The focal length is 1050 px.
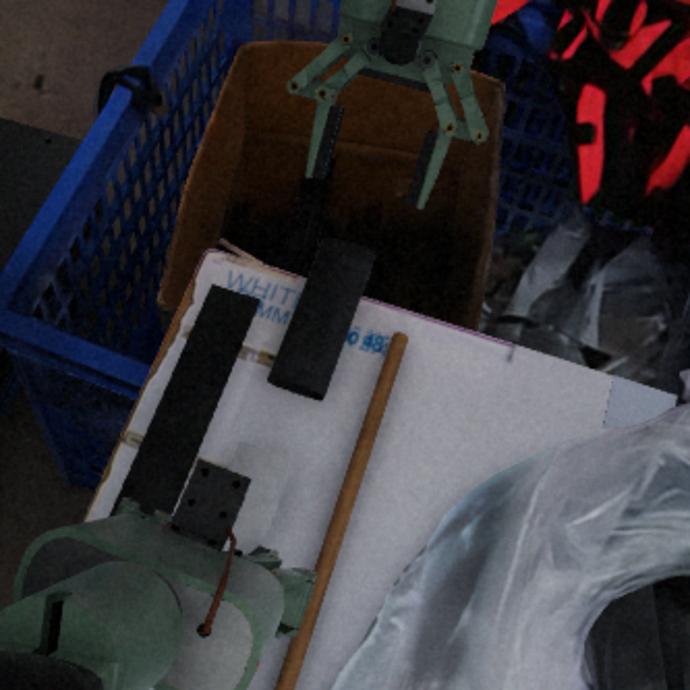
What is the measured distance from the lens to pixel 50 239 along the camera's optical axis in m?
1.063

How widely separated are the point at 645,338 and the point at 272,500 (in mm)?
914

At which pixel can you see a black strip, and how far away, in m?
(189, 425), 0.685 m

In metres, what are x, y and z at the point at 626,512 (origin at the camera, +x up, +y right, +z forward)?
(-0.089, 0.150, 0.595)

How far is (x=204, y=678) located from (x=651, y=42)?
3.171 feet

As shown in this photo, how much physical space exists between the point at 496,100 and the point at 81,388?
59.2 centimetres

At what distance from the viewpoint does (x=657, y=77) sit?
1.193 metres

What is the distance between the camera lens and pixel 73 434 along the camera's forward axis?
4.131 ft

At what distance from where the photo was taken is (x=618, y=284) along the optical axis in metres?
1.451

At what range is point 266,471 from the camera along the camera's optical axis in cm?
63.3

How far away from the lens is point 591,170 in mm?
1214

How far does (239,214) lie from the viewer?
4.424 feet

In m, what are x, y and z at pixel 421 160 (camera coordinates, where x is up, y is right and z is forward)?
(0.122, 0.049, 0.696)

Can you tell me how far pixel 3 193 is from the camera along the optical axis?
1228 millimetres

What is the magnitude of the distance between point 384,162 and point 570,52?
303mm
